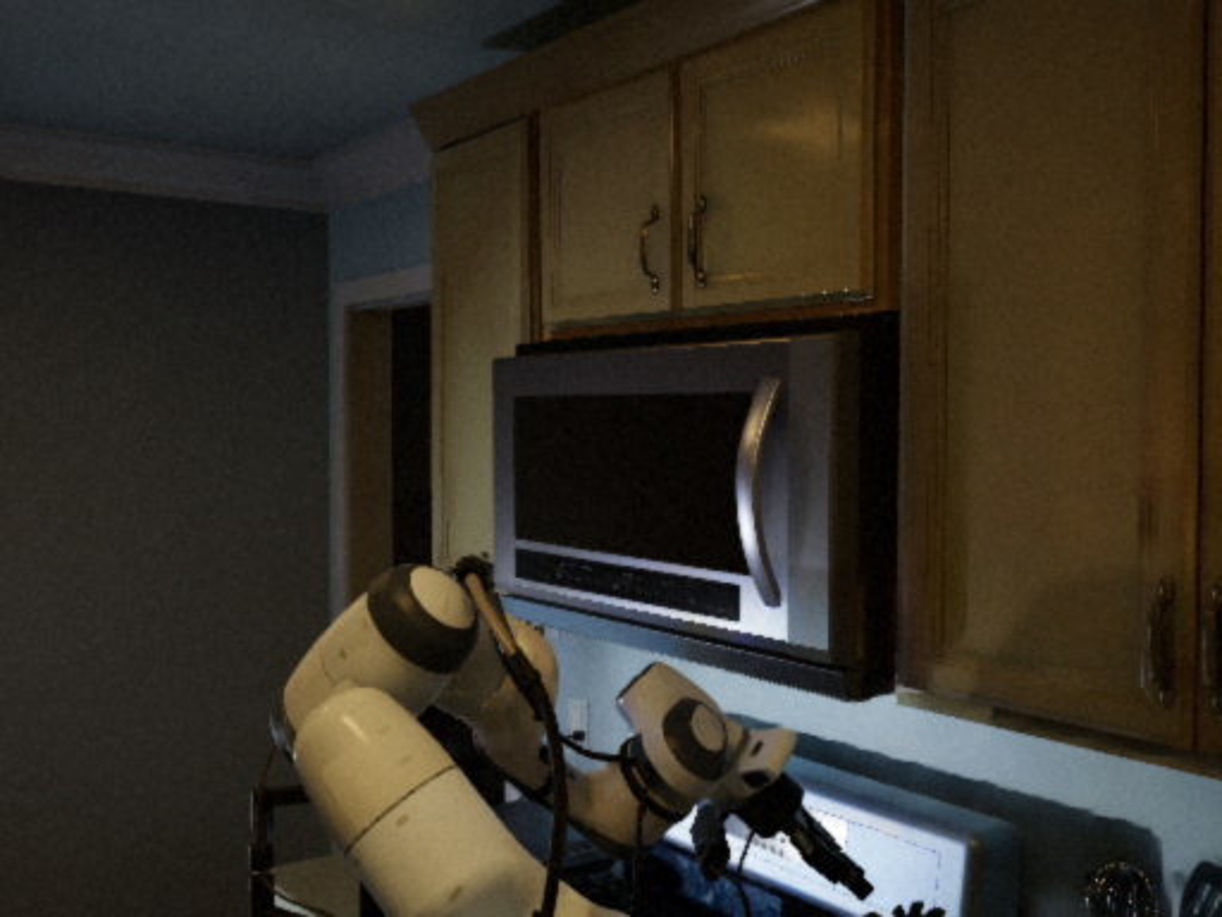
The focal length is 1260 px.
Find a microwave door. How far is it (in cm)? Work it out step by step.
Location: (614, 526)
Edges: (640, 346), (640, 620)
Size in the image = 620 - 346 = 274 px
True size ≈ 37.5 cm
Depth = focal length * true size / size in the image = 1260 * 37.5 / 274 = 172.4 cm
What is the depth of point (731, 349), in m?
1.565
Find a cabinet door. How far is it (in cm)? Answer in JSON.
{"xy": [1046, 435], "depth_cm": 130.4}
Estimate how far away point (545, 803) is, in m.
1.299
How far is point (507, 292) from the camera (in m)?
2.168
